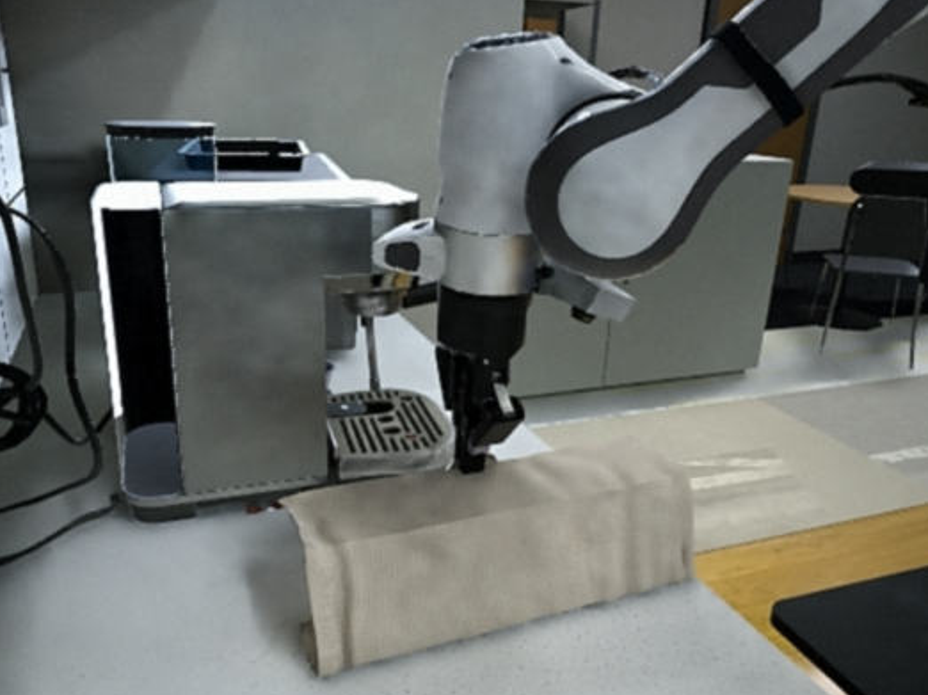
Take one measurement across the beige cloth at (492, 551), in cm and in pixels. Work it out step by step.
Physical size ≈ 13.1 cm
Opposite edges: (472, 473), (512, 625)
Apparent size = √((512 − 472)² + (625 − 473)²) = 157 px
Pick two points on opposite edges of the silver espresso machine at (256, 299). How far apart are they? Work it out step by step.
Physical size ≈ 30.2 cm
Opposite edges: (254, 181), (261, 497)
Apparent size = √((261 − 254)² + (497 − 181)²) = 316 px
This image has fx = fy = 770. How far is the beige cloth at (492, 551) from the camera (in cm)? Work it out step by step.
Distance from the camera = focal length × physical size ÷ apparent size = 770 × 13.1 ÷ 157 = 64.2 cm
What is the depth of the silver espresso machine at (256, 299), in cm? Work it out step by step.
Distance from the camera = focal length × physical size ÷ apparent size = 770 × 30.2 ÷ 316 = 73.6 cm
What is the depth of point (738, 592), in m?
2.07
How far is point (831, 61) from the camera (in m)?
0.40
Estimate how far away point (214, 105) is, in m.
1.48
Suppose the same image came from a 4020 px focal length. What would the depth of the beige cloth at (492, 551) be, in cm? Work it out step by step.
Distance from the camera = focal length × physical size ÷ apparent size = 4020 × 13.1 ÷ 157 = 335.4 cm
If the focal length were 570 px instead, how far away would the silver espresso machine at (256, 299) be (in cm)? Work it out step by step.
Distance from the camera = focal length × physical size ÷ apparent size = 570 × 30.2 ÷ 316 = 54.5 cm
